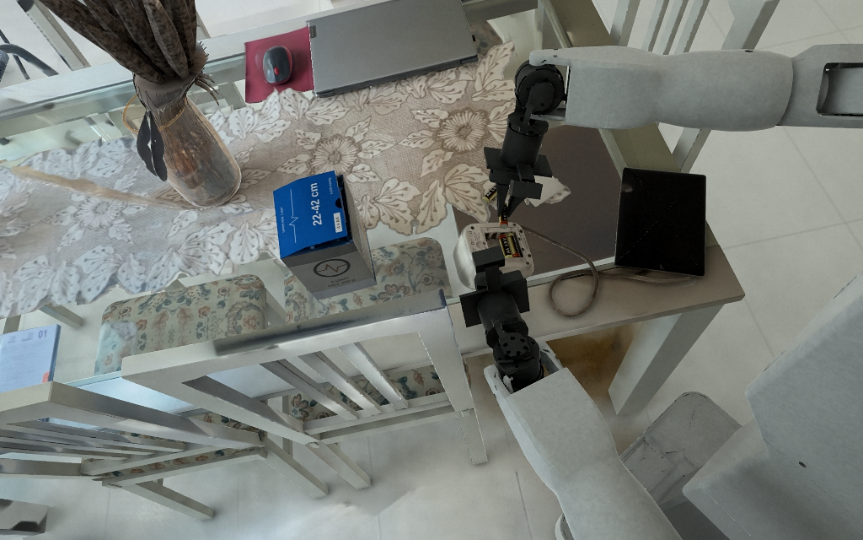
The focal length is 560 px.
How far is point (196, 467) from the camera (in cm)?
125.6
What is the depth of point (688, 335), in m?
1.106
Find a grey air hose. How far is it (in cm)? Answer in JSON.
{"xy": [650, 279], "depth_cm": 94.6}
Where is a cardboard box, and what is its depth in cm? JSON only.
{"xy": [329, 232], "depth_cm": 86.3}
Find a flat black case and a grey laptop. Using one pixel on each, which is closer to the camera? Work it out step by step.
Flat black case: at (656, 202), depth ≈ 100.2 cm
Grey laptop: at (411, 27), depth ≈ 131.1 cm
Depths: 100.2 < 131.1
Closer: flat black case
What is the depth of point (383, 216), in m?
1.085
